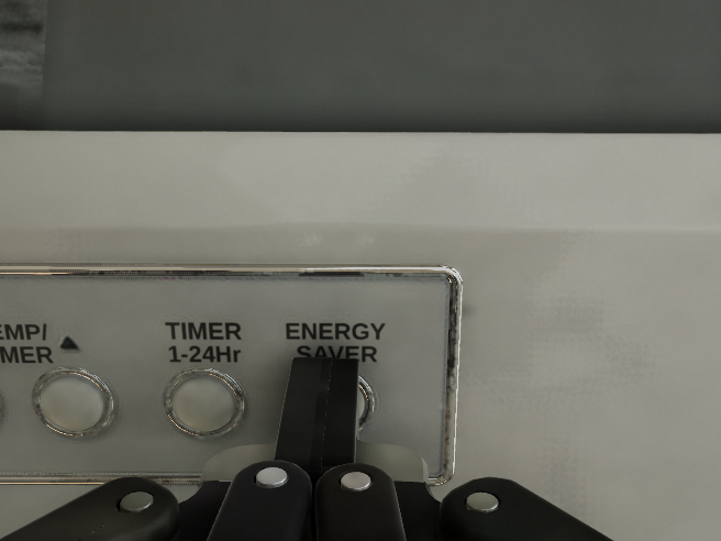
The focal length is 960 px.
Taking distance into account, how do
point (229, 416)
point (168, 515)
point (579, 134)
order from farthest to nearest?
point (229, 416)
point (579, 134)
point (168, 515)

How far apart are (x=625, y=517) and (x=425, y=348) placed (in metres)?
0.059

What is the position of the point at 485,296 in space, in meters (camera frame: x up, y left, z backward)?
(-0.005, -0.023, -0.180)

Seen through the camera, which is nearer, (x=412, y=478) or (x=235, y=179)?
(x=412, y=478)

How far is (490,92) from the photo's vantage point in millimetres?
182

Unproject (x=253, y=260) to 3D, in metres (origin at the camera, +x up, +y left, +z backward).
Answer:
(0.002, 0.020, -0.177)

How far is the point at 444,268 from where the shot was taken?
176mm

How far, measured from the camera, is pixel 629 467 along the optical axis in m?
0.195

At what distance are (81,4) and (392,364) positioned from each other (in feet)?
0.302

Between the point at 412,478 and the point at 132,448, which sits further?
the point at 132,448

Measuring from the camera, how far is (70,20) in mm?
186

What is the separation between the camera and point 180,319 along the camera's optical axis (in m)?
0.182

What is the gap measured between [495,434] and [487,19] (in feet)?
0.269

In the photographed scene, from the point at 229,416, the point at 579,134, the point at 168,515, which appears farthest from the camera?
the point at 229,416

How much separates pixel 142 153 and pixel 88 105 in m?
0.022

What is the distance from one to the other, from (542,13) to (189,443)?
0.110 meters

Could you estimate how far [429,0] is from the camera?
18.5 centimetres

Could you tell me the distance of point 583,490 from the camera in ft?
0.648

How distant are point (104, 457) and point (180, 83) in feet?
0.251

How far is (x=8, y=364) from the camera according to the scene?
187mm

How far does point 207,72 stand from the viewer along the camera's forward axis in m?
0.184

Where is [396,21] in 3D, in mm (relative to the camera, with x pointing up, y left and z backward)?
(48, -7, -185)

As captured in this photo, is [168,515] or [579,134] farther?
[579,134]
